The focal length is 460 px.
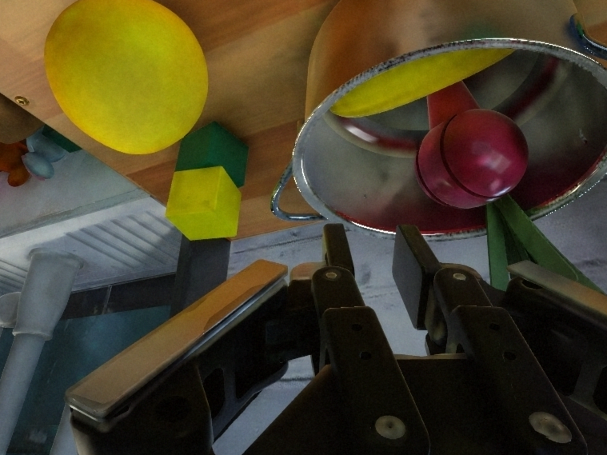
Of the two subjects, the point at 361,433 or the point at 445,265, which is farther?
the point at 445,265

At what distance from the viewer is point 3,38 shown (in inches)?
8.65

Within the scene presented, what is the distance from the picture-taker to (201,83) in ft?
0.636

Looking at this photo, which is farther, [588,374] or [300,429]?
[588,374]

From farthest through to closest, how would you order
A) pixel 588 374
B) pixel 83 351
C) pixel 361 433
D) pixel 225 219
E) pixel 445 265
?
1. pixel 83 351
2. pixel 225 219
3. pixel 445 265
4. pixel 588 374
5. pixel 361 433

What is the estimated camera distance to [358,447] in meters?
0.069

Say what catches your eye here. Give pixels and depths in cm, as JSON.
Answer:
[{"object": "green block", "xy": [205, 153], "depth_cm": 25.1}, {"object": "yellow block", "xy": [202, 201], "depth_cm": 24.0}, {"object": "grey faucet lever", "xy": [8, 307], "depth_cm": 41.8}, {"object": "large yellow fruit", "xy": [134, 67], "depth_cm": 17.3}]

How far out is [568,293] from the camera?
11.0 cm

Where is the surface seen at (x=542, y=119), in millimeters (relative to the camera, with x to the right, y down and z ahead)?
(119, -54, 222)

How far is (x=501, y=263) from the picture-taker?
0.697 ft

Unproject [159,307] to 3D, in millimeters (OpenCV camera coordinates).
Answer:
(-124, 69, 399)

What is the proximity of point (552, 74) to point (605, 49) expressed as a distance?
7.5 centimetres

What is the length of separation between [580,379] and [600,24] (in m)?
0.166

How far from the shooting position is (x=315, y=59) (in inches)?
7.41

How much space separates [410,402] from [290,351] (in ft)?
0.166

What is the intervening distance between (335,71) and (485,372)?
11.8 centimetres

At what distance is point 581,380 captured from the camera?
0.109 meters

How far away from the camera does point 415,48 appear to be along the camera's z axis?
0.141m
